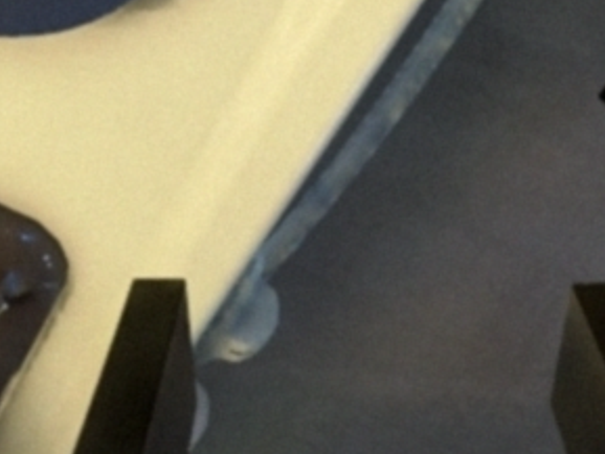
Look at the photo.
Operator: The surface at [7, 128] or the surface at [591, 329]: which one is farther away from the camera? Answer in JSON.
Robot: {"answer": "surface at [7, 128]"}
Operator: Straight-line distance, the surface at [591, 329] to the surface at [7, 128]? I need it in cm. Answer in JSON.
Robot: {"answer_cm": 18.7}
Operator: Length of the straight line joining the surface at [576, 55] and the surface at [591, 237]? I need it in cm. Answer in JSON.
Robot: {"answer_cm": 34.7}
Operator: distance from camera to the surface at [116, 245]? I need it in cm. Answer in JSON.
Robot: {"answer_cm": 25.4}
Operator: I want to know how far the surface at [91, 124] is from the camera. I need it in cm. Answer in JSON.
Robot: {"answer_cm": 22.9}
